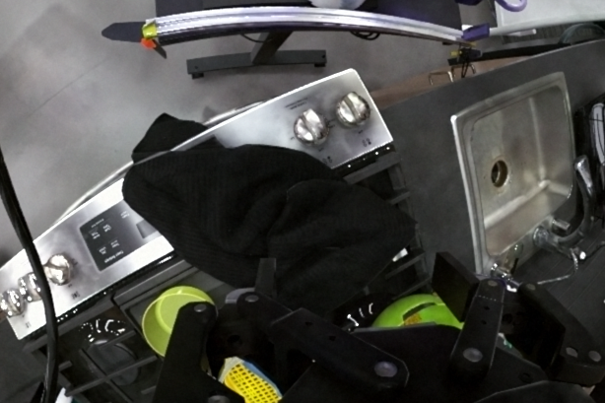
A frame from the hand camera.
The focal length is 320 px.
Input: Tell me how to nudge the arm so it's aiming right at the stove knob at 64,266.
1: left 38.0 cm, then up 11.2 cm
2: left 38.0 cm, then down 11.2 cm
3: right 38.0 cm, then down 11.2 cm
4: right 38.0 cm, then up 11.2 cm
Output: 2
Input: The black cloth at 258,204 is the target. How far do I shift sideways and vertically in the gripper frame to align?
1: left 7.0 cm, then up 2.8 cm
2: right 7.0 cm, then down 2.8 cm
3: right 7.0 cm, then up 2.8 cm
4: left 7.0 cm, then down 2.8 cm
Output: 4
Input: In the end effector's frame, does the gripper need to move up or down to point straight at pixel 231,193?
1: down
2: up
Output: 1
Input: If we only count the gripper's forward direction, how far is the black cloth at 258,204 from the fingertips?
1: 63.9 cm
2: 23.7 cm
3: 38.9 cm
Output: 2
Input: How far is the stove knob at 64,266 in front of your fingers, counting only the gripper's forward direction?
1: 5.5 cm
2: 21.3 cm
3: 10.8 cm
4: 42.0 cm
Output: 2
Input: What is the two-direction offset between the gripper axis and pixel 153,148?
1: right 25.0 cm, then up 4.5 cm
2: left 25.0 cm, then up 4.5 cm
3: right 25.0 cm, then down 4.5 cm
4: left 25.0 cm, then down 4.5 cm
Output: 2
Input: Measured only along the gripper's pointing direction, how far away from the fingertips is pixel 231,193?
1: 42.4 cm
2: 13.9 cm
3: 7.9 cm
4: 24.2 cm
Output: 4
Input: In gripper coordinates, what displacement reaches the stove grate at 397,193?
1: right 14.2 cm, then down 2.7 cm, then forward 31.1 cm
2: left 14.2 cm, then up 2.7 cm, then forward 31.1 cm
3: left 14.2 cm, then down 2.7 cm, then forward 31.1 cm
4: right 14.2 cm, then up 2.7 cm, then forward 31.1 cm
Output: 1
